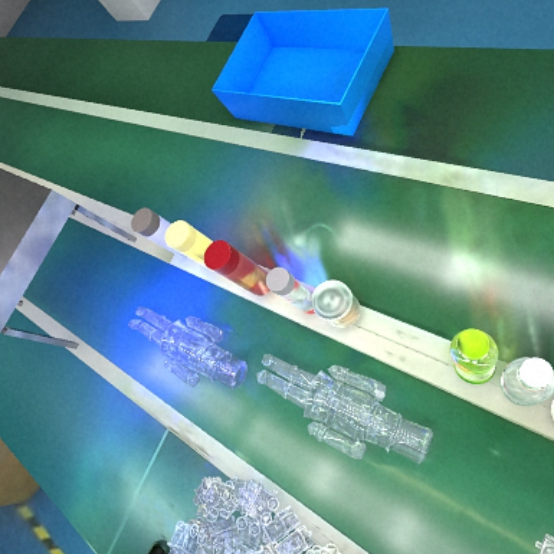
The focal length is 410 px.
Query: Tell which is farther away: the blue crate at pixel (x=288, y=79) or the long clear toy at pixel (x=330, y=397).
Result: the blue crate
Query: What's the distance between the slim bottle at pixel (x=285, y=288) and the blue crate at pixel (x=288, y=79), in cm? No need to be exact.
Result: roughly 70 centimetres
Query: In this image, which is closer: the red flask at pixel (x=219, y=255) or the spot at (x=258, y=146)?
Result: the red flask at pixel (x=219, y=255)
